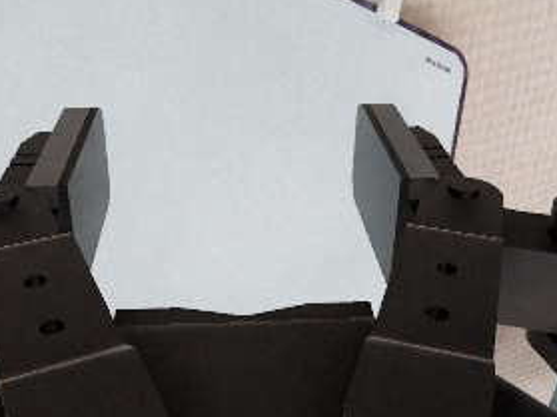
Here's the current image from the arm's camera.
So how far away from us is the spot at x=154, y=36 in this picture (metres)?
Somewhere near 0.32 m.
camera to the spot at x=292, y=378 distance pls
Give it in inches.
About 3 in from the camera.
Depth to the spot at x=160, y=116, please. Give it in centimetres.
33 cm.
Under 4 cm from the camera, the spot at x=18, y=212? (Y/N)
N
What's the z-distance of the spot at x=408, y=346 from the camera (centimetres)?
Looks like 7 cm.
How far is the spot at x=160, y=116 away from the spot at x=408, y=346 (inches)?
Close to 11 in.
